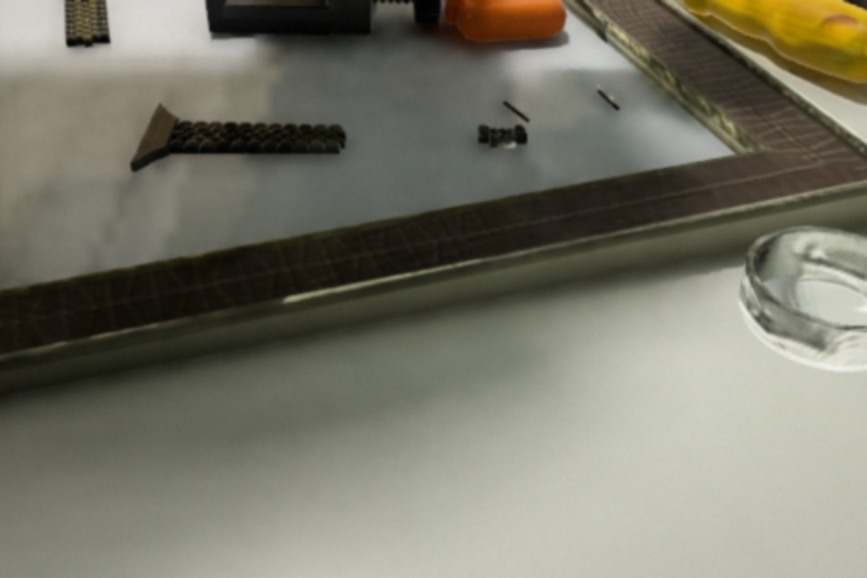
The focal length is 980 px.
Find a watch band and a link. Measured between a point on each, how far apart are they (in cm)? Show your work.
Watch band: at (242, 139), depth ≈ 26.4 cm
Link: at (489, 136), depth ≈ 26.7 cm
Gap across the image ≈ 6.7 cm
Depth gap = 26.7 − 26.4 = 0.3 cm
Total distance = √(gap across the image² + depth gap²) = √(6.7² + 0.3²) = 6.7 cm
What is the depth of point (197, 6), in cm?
34.0
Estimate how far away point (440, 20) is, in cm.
33.2
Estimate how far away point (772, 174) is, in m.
0.248
